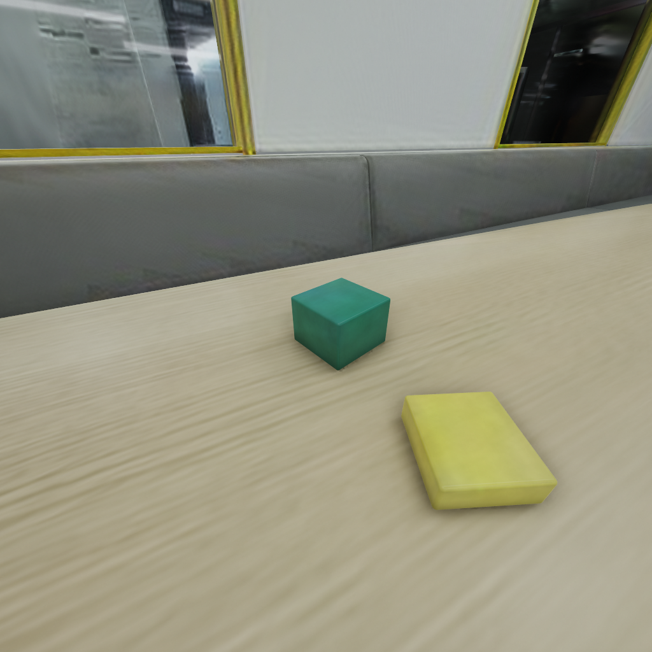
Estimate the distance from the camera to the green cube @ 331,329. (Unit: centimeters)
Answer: About 11.4 cm
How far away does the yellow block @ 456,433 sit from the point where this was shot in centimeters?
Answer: About 8.4 cm
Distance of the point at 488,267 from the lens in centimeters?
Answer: About 22.2 cm
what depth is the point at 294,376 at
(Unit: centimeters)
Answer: About 12.1 cm
